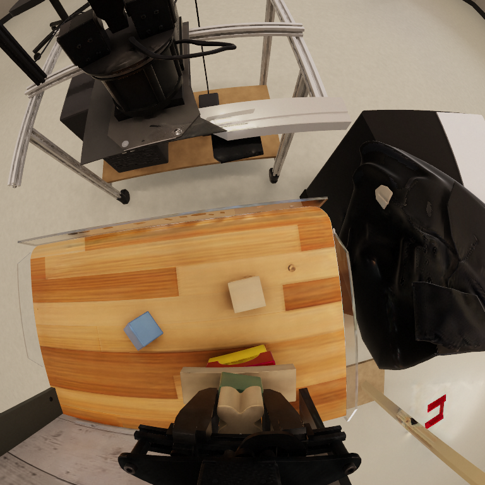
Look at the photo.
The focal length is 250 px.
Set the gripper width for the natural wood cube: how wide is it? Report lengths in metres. 0.029
